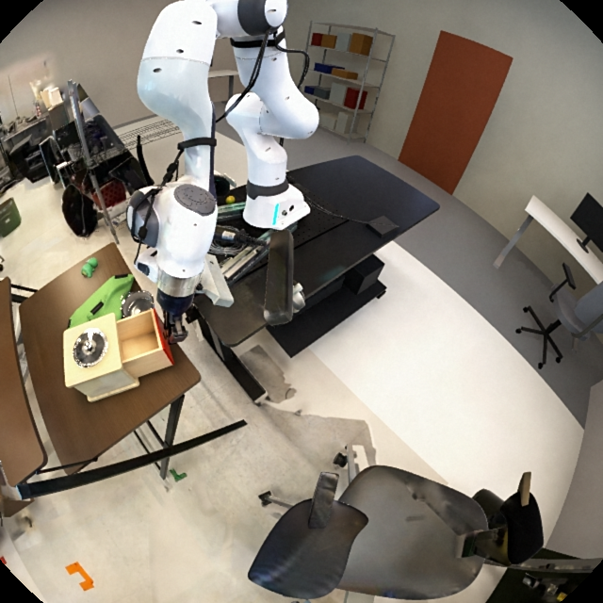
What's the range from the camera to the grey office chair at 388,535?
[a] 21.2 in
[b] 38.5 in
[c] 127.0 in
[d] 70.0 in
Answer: a
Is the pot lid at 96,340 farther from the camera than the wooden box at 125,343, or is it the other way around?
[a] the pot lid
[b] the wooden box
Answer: b
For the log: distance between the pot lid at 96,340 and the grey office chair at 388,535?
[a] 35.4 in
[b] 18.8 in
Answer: a
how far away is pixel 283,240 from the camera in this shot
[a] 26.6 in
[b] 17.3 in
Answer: b
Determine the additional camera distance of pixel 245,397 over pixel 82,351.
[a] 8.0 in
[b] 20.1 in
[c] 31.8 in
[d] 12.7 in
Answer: c
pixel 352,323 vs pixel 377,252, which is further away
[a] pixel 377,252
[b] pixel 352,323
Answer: a
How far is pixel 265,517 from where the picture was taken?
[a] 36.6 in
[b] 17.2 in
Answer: a
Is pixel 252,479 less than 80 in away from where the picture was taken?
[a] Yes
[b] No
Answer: a
